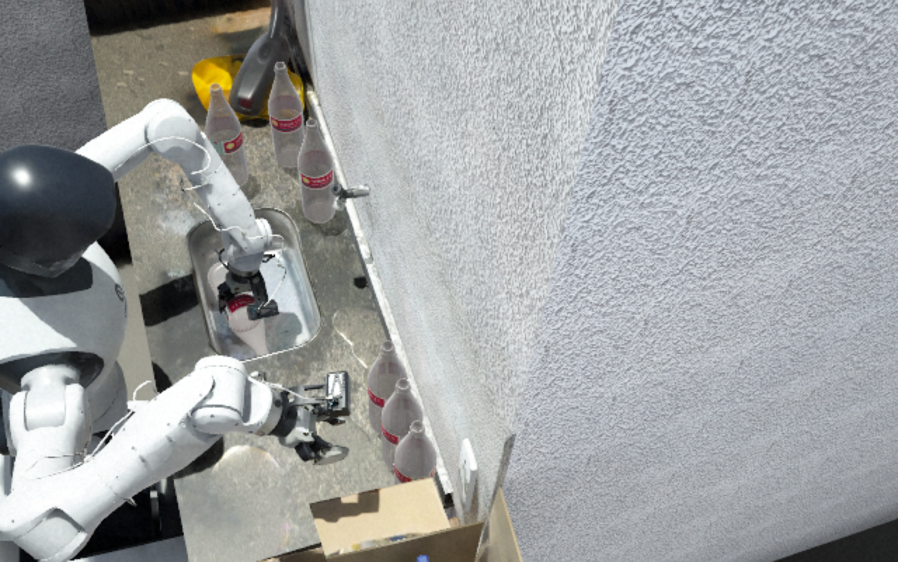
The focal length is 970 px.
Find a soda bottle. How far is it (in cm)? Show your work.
Pixel: (320, 162)
Endpoints: (298, 172), (333, 170)
Size in pixels = √((333 − 298)² + (172 − 170)²) = 35 px
True size ≈ 8.1 cm
Depth = focal length × true size ÷ size in pixels = 970 × 8.1 ÷ 35 = 224.5 cm
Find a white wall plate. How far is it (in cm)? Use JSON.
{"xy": [465, 489], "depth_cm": 177.9}
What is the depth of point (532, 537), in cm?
191.7
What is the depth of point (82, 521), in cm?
141.8
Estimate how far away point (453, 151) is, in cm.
139.4
